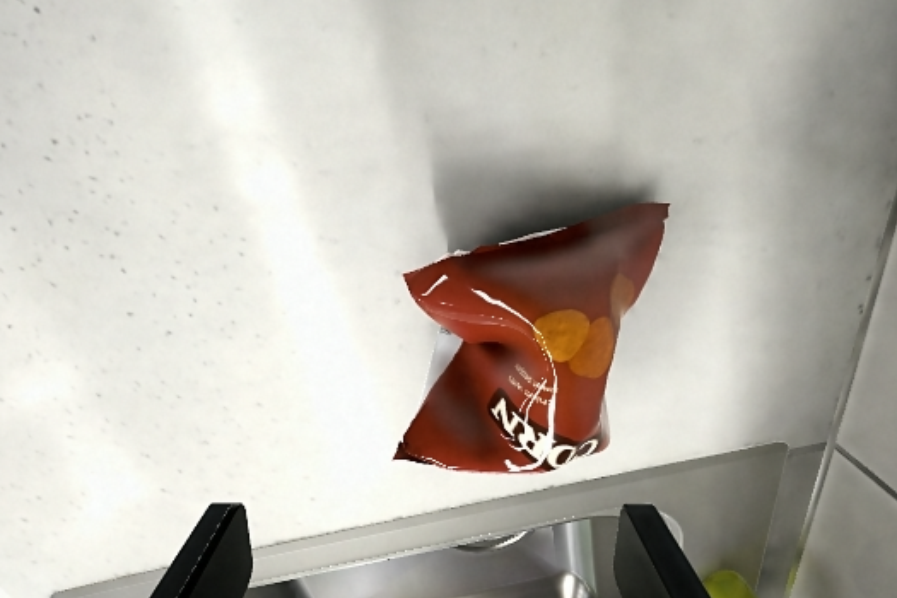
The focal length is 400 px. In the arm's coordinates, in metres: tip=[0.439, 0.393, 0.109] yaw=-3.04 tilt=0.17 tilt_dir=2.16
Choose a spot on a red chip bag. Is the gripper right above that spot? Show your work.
Red chip bag: at (542, 347)
Going straight down, the gripper lands at: (417, 280)
Offset right in the image: about 0.049 m
Offset up in the image: about -0.001 m
Image right, in the arm's axes = (cos(yaw), sin(yaw)) = (cos(-3.04), sin(-3.04)) = (-0.995, -0.101)
Image up, in the arm's axes = (-sin(yaw), cos(yaw)) = (0.101, -0.995)
Move = offset right * image right + offset up * image up = 0.049 * (-0.995, -0.101) + (-0.001) * (0.101, -0.995) = (-0.049, -0.004) m
Goal = tip + move = (0.439, 0.393) + (-0.049, -0.004) = (0.390, 0.389) m
Length of the move = sqrt((-0.049)^2 + (-0.004)^2) = 0.049 m
Lined up (within 0.02 m)? 0.049 >= 0.02, so no
